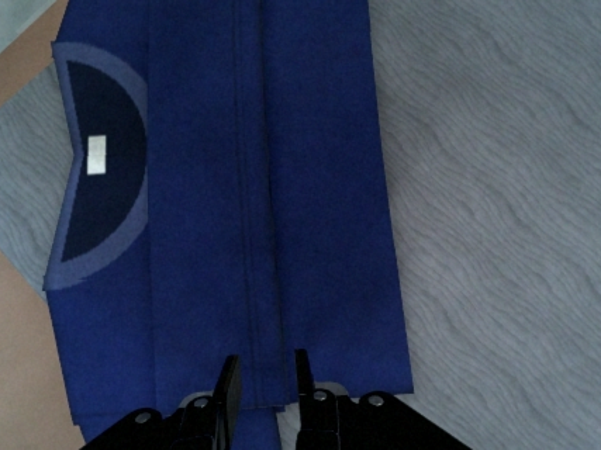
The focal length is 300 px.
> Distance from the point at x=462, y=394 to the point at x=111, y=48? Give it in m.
approx. 0.32 metres
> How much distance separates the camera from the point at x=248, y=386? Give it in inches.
approx. 7 inches
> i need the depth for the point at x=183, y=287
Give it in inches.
approx. 7 inches
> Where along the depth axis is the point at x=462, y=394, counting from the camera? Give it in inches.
approx. 7 inches
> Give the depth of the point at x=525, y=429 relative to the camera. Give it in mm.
approx. 188 millimetres
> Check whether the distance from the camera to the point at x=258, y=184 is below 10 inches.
yes
